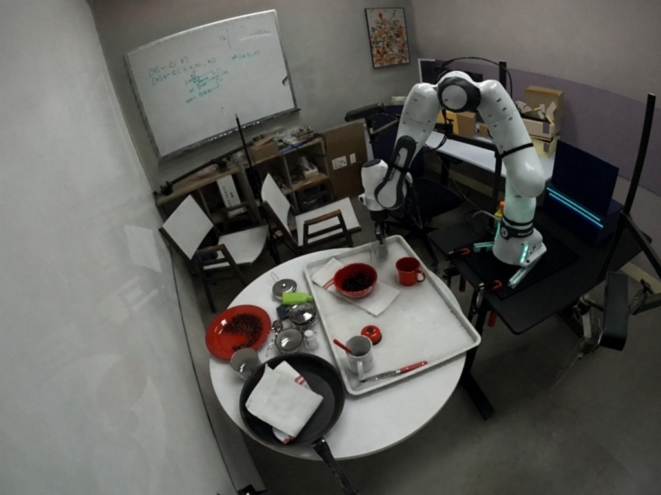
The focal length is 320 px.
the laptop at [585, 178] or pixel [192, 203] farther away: pixel [192, 203]
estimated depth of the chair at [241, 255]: 2.10m
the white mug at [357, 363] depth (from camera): 0.85m
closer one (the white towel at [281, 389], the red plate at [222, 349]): the white towel
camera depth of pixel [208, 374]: 1.42m
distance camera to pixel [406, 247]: 1.32m
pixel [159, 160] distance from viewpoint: 2.18m
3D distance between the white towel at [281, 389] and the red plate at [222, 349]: 0.36m
